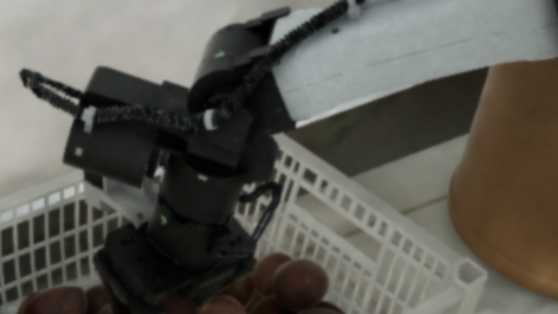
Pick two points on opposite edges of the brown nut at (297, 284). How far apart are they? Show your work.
True size ≈ 4.8 cm
Edges: (272, 284), (328, 284)
Size in pixels = 328 - 272 = 56 px
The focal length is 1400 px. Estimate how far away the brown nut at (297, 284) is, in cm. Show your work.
Depth = focal length · true size / size in pixels = 1400 · 4.8 / 56 = 120.0 cm
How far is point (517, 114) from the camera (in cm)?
125.6
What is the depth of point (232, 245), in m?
1.059
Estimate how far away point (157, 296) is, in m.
1.018
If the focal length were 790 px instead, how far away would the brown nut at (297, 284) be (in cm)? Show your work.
Depth = focal length · true size / size in pixels = 790 · 4.8 / 56 = 67.7 cm
